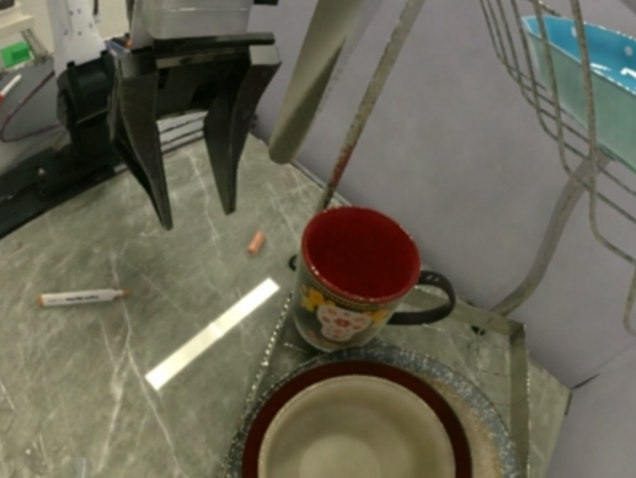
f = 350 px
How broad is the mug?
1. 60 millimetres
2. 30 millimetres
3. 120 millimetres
3
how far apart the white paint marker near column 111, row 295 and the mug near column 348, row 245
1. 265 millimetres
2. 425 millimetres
1
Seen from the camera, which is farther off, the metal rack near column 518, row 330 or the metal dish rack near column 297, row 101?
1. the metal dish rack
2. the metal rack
2
